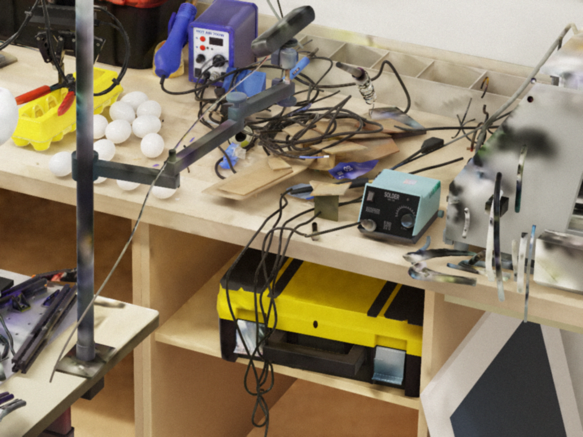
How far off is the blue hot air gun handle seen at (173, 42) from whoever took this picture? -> 15.4 feet
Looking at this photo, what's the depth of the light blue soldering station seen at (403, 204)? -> 13.5 feet
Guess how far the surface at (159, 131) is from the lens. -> 14.9 feet
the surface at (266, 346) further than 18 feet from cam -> No
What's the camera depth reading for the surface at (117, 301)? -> 13.1 feet
